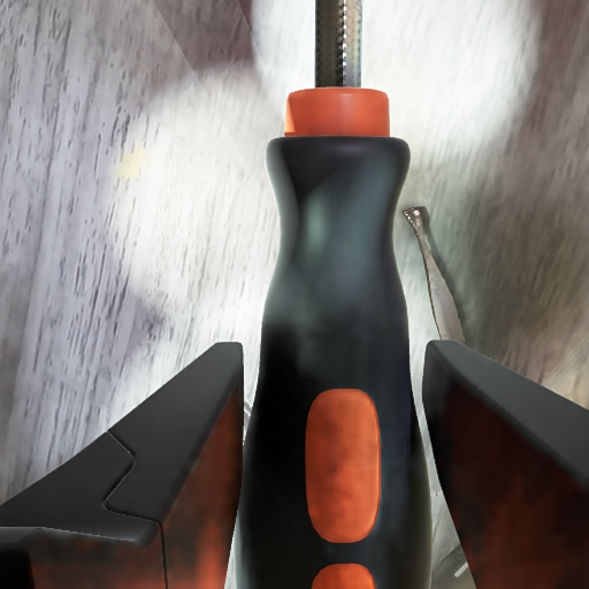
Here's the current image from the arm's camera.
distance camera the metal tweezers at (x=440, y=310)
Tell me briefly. Close to 22 cm.
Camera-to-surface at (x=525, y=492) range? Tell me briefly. It's 7 cm away.
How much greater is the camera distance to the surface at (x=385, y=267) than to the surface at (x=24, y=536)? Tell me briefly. About 7 cm further away.
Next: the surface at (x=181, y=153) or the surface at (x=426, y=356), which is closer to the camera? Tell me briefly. The nearer one is the surface at (x=426, y=356).
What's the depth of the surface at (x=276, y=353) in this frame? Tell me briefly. Around 10 cm.
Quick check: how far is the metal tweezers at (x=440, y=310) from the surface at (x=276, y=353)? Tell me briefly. roughly 13 cm
